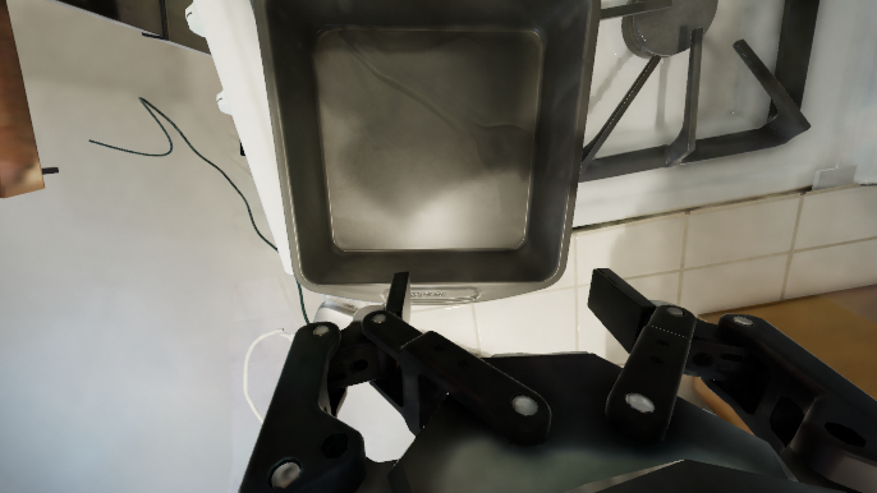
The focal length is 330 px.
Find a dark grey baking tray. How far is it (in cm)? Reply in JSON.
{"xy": [445, 127], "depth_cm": 27.3}
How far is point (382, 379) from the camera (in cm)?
11.7
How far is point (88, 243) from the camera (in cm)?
128.4
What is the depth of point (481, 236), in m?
0.30
